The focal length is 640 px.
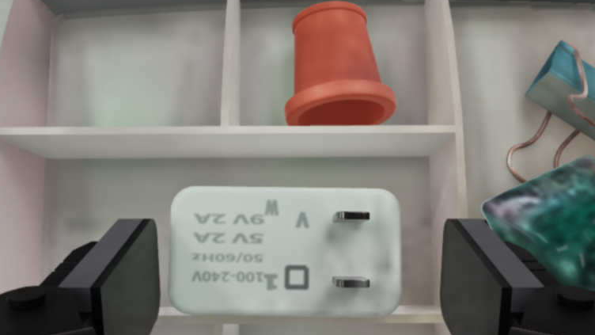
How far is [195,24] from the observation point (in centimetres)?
19.3

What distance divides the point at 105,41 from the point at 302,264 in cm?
10.0

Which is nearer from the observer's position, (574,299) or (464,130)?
(574,299)

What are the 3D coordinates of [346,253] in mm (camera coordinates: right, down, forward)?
(10, 18, 135)

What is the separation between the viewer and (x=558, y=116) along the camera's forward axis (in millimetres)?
187

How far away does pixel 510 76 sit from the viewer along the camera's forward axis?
0.626 feet

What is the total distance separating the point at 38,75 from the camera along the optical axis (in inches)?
7.17

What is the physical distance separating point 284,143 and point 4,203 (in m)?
0.072

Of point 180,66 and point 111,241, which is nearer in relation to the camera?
point 111,241

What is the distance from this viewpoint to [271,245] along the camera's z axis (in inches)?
5.31

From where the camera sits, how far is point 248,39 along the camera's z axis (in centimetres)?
19.2

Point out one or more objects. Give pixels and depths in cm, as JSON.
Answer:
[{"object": "teal binder clip", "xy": [564, 78], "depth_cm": 17.7}, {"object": "small white block", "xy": [341, 235], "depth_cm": 13.5}, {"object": "small red container", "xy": [323, 51], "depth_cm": 16.7}]

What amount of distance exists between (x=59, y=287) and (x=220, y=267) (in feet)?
0.145

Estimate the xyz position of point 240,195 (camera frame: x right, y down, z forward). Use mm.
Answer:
(-12, 6, 136)

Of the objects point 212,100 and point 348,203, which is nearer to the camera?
point 348,203

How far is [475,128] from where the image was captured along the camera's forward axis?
18.9cm

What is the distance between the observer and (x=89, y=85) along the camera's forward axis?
19.0cm

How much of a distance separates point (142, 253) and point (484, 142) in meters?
0.110
